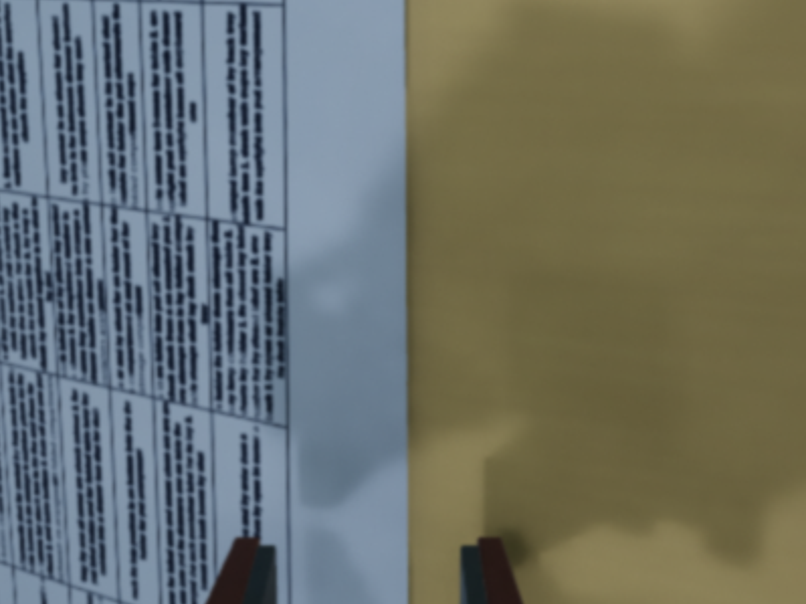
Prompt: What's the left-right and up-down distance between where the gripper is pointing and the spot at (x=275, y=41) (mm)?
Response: left 18 mm, up 95 mm

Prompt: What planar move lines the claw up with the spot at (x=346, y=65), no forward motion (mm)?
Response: left 5 mm, up 91 mm

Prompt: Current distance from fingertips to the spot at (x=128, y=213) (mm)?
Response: approximately 93 mm

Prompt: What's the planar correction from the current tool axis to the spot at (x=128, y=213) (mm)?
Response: left 53 mm, up 58 mm

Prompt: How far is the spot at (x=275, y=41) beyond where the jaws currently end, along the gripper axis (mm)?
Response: approximately 34 mm

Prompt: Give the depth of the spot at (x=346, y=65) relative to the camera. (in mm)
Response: approximately 176 mm

